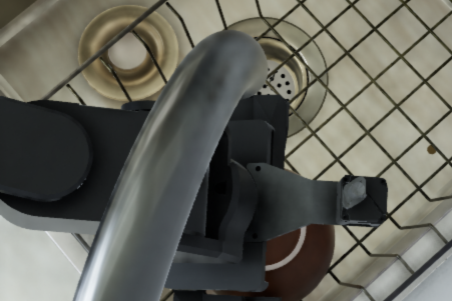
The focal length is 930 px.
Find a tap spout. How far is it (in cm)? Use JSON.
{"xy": [215, 71], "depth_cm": 29.1}
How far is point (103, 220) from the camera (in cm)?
26.1
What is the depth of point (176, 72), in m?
0.29
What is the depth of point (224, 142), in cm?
51.1
